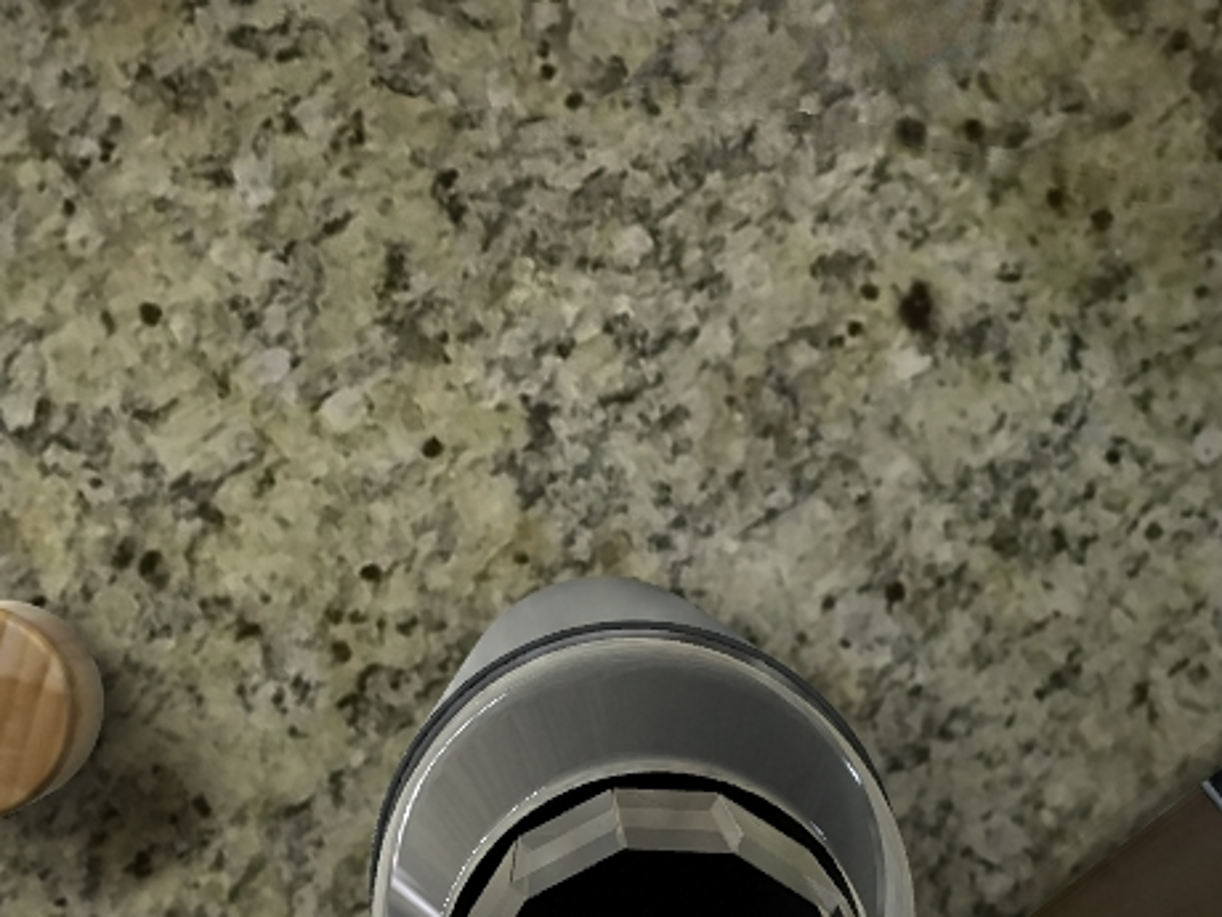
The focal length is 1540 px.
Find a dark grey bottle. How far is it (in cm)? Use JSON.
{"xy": [636, 873], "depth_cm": 35.6}
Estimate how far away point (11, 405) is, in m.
0.371
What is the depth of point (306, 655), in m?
0.370
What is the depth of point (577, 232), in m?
0.370
